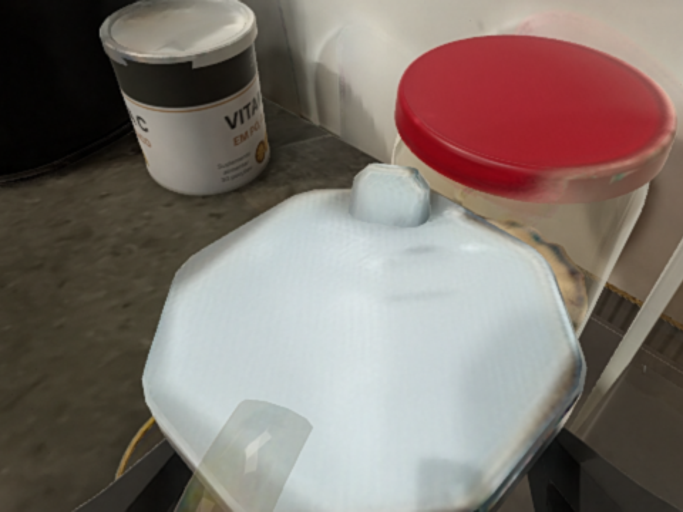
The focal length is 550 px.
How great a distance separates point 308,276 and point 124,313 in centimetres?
23.6

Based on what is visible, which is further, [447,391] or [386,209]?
[386,209]

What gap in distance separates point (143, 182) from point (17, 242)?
0.296 feet

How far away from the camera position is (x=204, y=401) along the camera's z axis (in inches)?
3.75

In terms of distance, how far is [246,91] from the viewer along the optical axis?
14.19 inches

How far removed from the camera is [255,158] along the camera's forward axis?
0.396 metres

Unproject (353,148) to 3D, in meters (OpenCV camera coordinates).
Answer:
(0.010, -0.085, 0.432)

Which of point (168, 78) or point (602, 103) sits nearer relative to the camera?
point (602, 103)

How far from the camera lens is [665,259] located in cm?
30.1

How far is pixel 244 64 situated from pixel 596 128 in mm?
236

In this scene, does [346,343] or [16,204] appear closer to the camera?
[346,343]

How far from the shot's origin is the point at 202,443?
0.295 feet

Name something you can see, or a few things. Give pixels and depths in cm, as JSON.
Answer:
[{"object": "white supplement can", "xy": [221, 130], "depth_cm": 35.9}, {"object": "small clear container", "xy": [251, 457], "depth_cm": 6.0}]

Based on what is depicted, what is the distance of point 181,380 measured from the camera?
0.099 metres

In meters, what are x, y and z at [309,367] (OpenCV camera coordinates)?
(-0.006, 0.020, 0.100)

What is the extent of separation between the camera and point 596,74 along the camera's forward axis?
20.8 centimetres

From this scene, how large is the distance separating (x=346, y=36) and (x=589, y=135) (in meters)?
0.252

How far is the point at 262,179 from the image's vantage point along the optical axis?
40.5 cm
